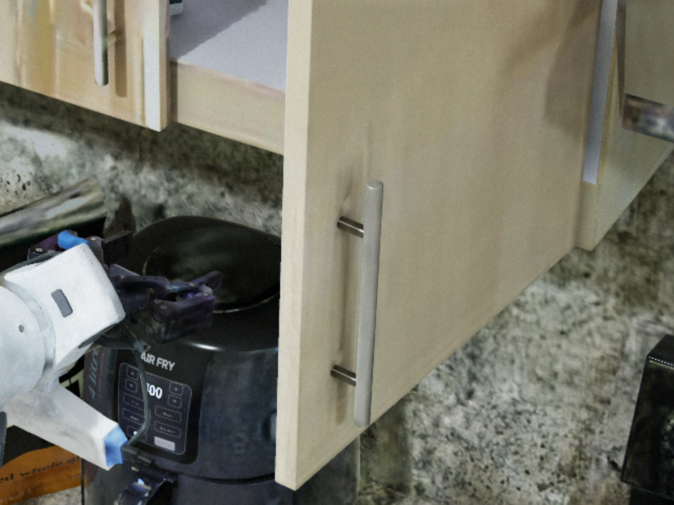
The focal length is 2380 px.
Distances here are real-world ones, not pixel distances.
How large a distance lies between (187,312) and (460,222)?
221mm

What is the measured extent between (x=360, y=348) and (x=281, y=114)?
0.460 metres

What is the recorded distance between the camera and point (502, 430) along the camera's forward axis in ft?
8.333

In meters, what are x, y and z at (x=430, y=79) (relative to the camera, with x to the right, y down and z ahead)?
(0.066, -0.123, 1.690)

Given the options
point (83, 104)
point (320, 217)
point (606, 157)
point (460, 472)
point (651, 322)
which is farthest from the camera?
point (460, 472)

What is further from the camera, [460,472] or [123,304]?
[460,472]

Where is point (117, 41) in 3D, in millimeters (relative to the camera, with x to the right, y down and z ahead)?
(-195, -188, 2120)

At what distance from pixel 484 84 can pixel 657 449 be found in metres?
0.680

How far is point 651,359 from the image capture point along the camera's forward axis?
2.311 meters

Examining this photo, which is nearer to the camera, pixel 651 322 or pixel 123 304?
pixel 123 304

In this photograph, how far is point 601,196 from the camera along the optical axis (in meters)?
1.995

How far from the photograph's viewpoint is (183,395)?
2.359 m

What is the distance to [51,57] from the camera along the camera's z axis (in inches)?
85.39

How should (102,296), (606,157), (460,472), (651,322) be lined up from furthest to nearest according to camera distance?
(460,472)
(651,322)
(606,157)
(102,296)

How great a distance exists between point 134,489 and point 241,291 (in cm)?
22.8

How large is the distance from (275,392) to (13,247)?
1.139ft

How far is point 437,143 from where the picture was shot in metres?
1.736

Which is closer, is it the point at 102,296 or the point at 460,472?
the point at 102,296

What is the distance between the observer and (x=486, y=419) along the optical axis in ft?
8.343

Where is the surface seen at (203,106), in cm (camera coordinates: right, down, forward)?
(-12.0, -13.1, 214.3)

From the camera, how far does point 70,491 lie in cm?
263.8

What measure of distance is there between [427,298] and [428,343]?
0.047 metres

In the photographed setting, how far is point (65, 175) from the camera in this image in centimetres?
266.2
